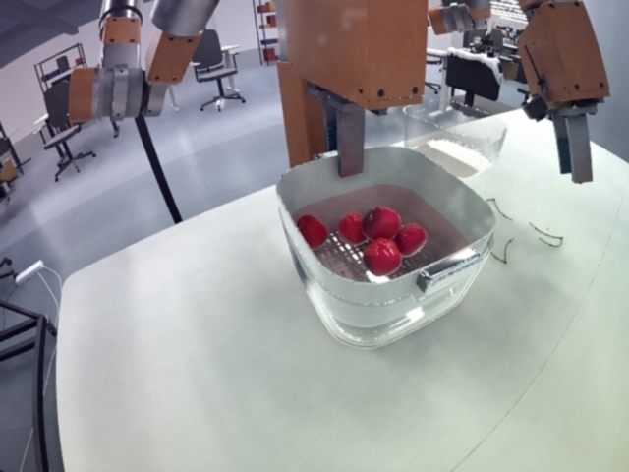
Query: Judge whether the translucent basin @ (390, 325) lies more than 20 inches away from the camera. Return a boolean.
Result: false
Query: So how far away from us is the red cherry @ (379, 216) in this picture? Answer in a sentence.
Result: The red cherry @ (379, 216) appears at a camera distance of 9.1 inches.
Query: Tell me which of the spot at (146, 451) and the spot at (454, 333) is more distant from the lens. Answer in a sentence.
Result: Between the spot at (146, 451) and the spot at (454, 333), the greater distance from the camera belongs to the spot at (454, 333).
